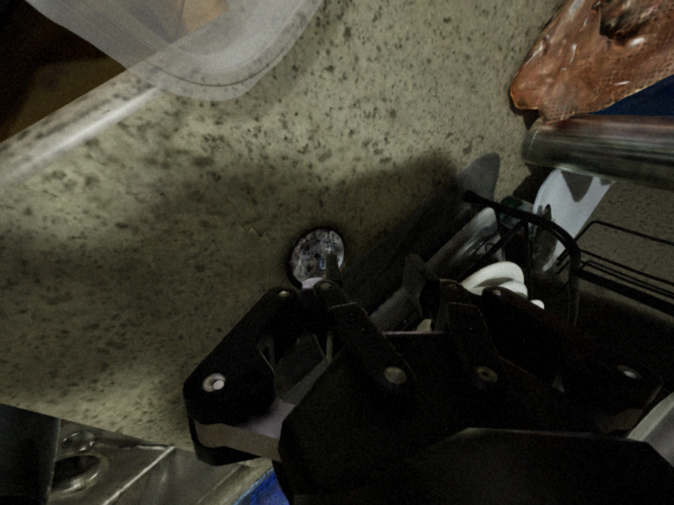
Prompt: Tell me how far into the scene the black rack at pixel (461, 251) sits, measured from the camera.
1: 7.5 in
2: 14.9 in
Response: 2

Prompt: Please tell me the depth of the spot at (536, 216) as seen from the camera.
1: 12.5 in
2: 8.9 in
3: 17.5 in
Response: 1

Prompt: Which has the larger distance to the camera, the spot at (586, 402) or the spot at (347, 277)?
1: the spot at (347, 277)
2: the spot at (586, 402)
Response: 1

Prompt: i need the depth for the spot at (657, 160)
1: 44.2 in
2: 22.4 in
3: 5.8 in
4: 11.4 in
Response: 4

Prompt: i need the depth for the spot at (198, 406)
1: 2.7 in
2: 5.8 in
3: 12.6 in
Response: 1

